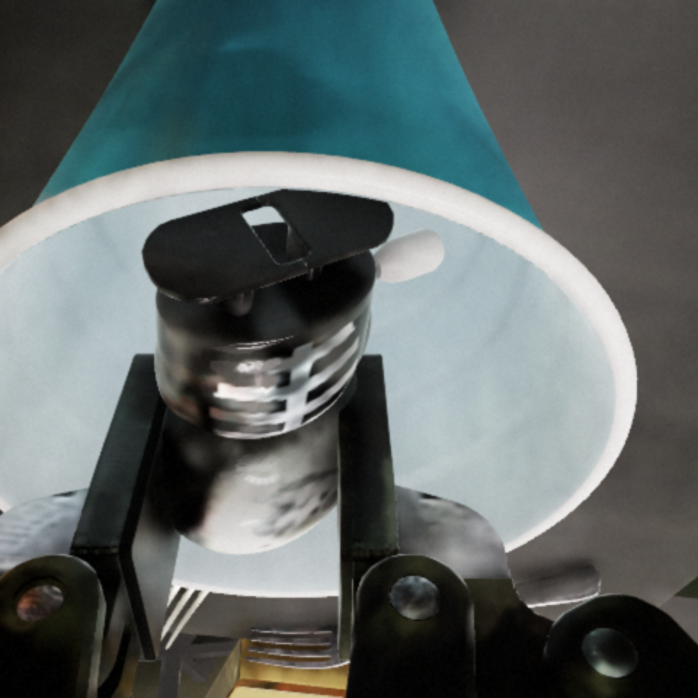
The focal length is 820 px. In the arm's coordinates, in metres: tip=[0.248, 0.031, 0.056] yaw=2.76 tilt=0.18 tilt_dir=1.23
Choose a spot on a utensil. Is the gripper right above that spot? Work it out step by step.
Utensil: at (579, 582)
Where the gripper would land: (285, 54)
Gap right in the image: about 0.128 m
Gap up in the image: about -0.263 m
Image right, in the arm's axes = (cos(yaw), sin(yaw)) = (cos(2.76), sin(2.76)) = (-0.928, 0.372)
Image up, in the arm's axes = (-sin(yaw), cos(yaw)) = (-0.372, -0.928)
Move = gap right * image right + gap up * image up = 0.128 * (-0.928, 0.372) + (-0.263) * (-0.372, -0.928) = (-0.021, 0.292) m
New position = tip + move = (0.248, 0.031) + (-0.021, 0.292) = (0.227, 0.323) m
Distance to move = sqrt((-0.021)^2 + 0.292^2) = 0.293 m
Lined up (within 0.02 m)? 0.293 >= 0.02, so no
